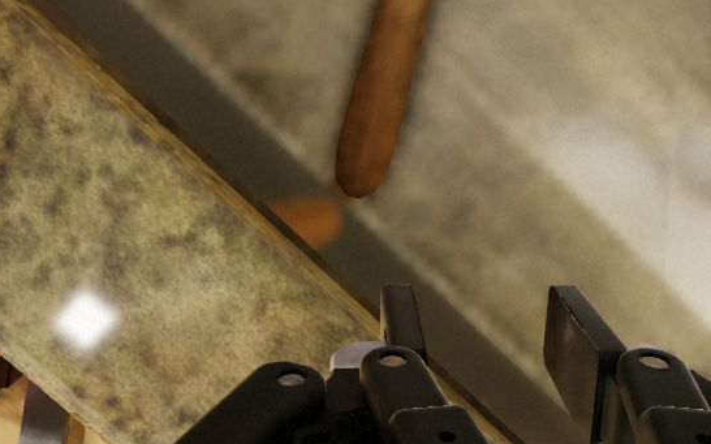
<question>Estimate the camera's range to the wooden spatula at (358, 164).
[1] 1308 millimeters
[2] 353 millimeters
[3] 183 millimeters
[4] 679 millimeters</question>
<answer>2</answer>
<question>What's the depth to point (401, 55)?
[1] 585 millimeters
[2] 342 millimeters</question>
<answer>2</answer>
<question>I'm trying to figure out if point (460, 169) or point (352, 242) is closer to the camera. Which?
[1] point (352, 242)
[2] point (460, 169)</question>
<answer>1</answer>
